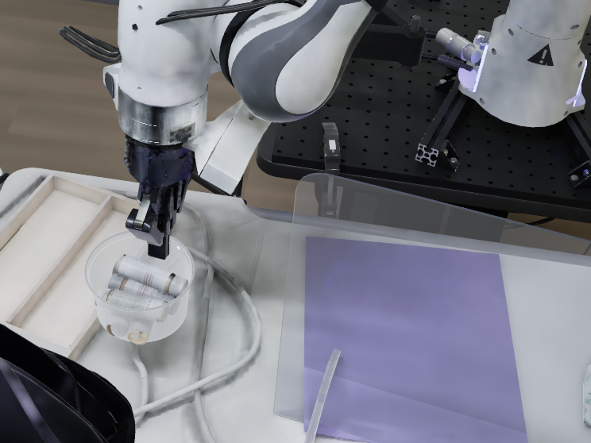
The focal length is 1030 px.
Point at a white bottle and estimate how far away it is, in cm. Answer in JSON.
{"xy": [130, 263], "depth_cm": 111.5}
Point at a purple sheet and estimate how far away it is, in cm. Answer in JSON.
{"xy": [326, 431], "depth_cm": 115.0}
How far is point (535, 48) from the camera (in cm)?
140.2
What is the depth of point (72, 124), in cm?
260.3
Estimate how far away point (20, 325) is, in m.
1.220
